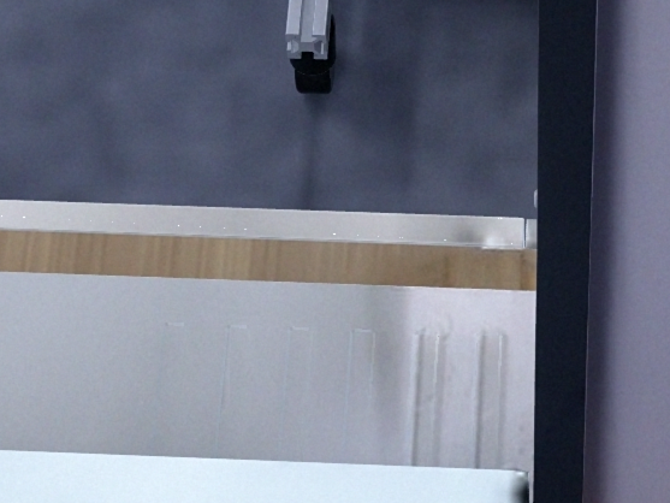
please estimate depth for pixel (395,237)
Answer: Approximately 127 cm.
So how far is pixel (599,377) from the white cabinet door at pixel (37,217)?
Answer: roughly 35 cm
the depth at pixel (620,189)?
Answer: The camera is 90 cm from pixel (620,189).
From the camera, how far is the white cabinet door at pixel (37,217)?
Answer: The white cabinet door at pixel (37,217) sits about 128 cm away.
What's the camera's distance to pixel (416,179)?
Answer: Depth: 187 cm.
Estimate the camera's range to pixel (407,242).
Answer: It's about 127 cm away.
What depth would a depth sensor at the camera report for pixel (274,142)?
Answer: That's 189 cm.
